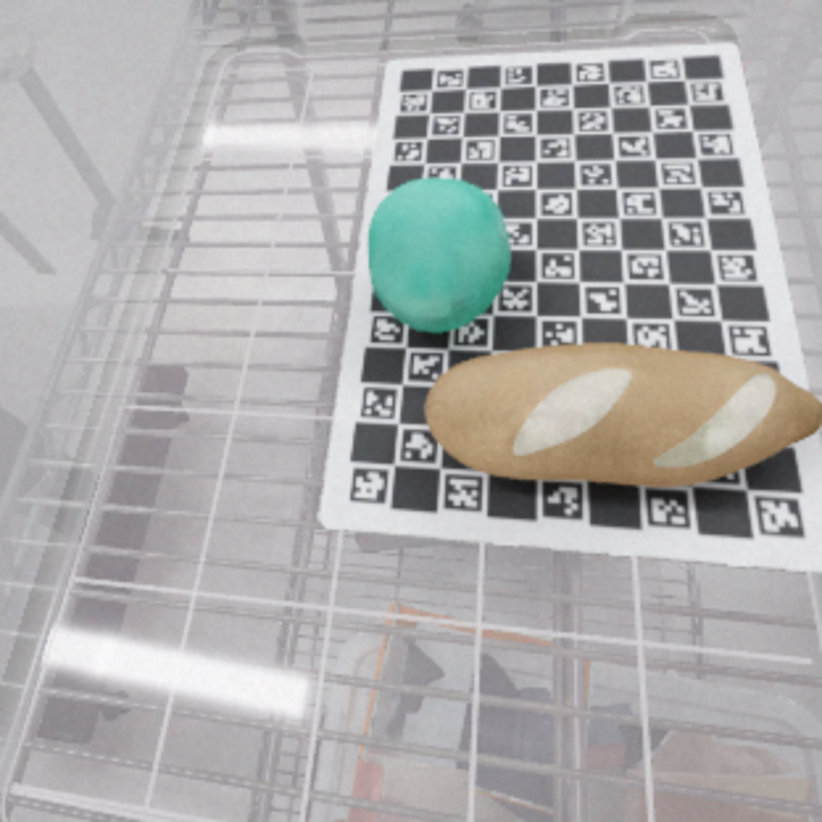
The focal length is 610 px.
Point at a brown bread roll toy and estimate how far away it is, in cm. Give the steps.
Pixel: (641, 428)
Edge pixels: (624, 343), (624, 484)
Apparent size = 484 - 343 = 141 px
Actual size: about 5.1 cm
Distance = focal length * actual size / apparent size = 610 * 5.1 / 141 = 22.1 cm
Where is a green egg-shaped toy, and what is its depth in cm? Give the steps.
Pixel: (425, 241)
Edge pixels: (438, 176), (438, 333)
Apparent size = 333 - 176 = 157 px
Actual size: about 6.4 cm
Distance = focal length * actual size / apparent size = 610 * 6.4 / 157 = 24.9 cm
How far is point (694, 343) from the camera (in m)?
0.27
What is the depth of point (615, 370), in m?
0.21
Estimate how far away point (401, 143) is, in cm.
35.1
